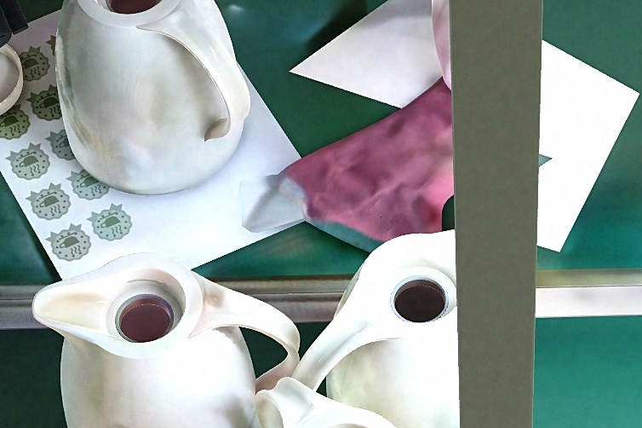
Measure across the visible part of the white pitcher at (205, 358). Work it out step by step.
Real size ≈ 18.5 cm
Edge pixels: (63, 406), (296, 329)
Size in the image = √((296 - 63)² + (406 - 329)²) = 245 px
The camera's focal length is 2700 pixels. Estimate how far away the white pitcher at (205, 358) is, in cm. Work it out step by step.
Depth = focal length · real size / size in the image = 2700 · 18.5 / 245 = 203.9 cm
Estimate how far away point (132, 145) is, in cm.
218.4
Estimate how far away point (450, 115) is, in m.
2.267
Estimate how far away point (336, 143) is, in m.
2.267
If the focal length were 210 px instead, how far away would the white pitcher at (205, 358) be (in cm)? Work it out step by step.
Depth = focal length · real size / size in the image = 210 · 18.5 / 245 = 15.9 cm
